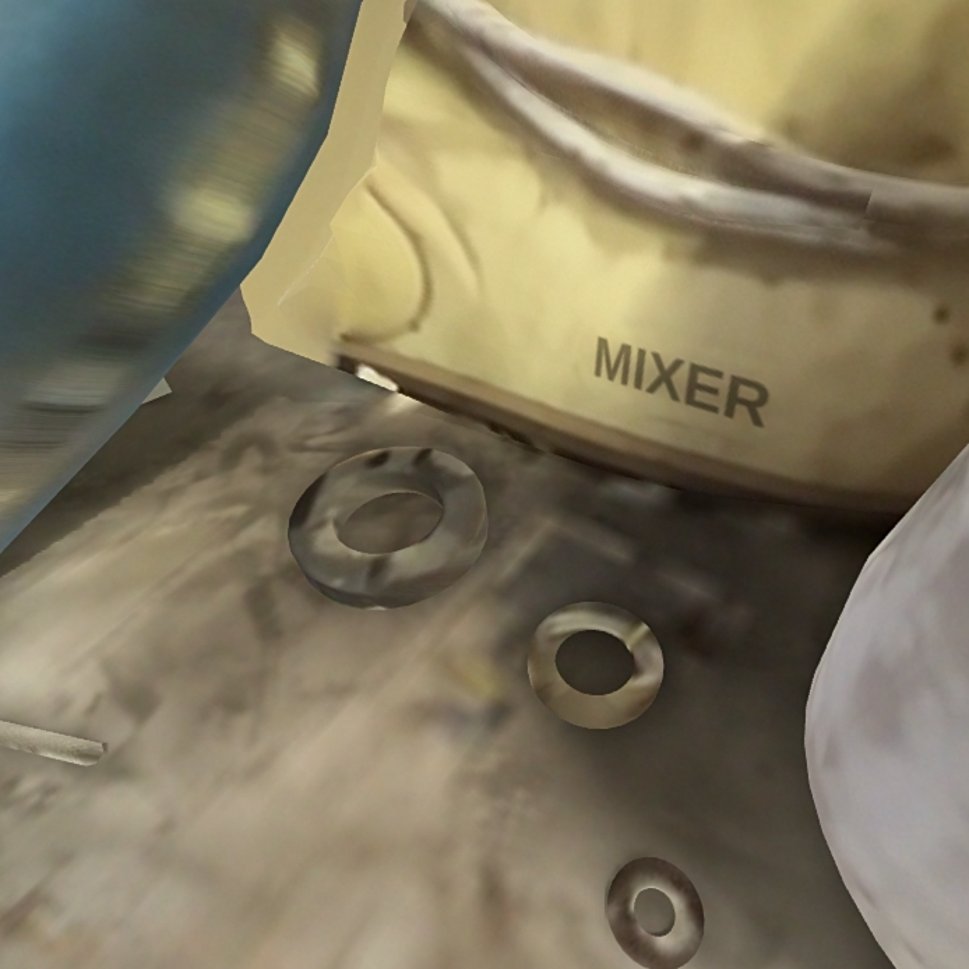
[request] how wide would u say the washer at x=599, y=616 is
A rough figure will do. Use a full sentence.
[reply] The real-world width of the washer at x=599, y=616 is close to 0.03 meters.
[request] The small washer at x=633, y=940 and the washer at x=599, y=616: which one is nearer to the camera? Use a full sentence.
[reply] Between the small washer at x=633, y=940 and the washer at x=599, y=616, the one that comes first in depth is the small washer.
